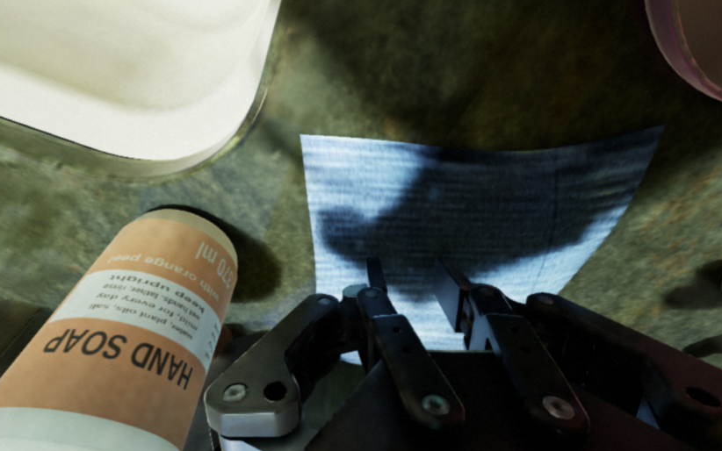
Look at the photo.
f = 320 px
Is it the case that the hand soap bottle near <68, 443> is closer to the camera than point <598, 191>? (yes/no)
yes
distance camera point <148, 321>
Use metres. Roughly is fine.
0.11 metres
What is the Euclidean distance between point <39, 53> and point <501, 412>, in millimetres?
266 millimetres
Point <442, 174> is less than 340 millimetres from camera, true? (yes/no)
yes
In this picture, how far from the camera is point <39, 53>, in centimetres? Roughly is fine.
16 centimetres
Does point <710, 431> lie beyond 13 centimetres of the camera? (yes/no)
no
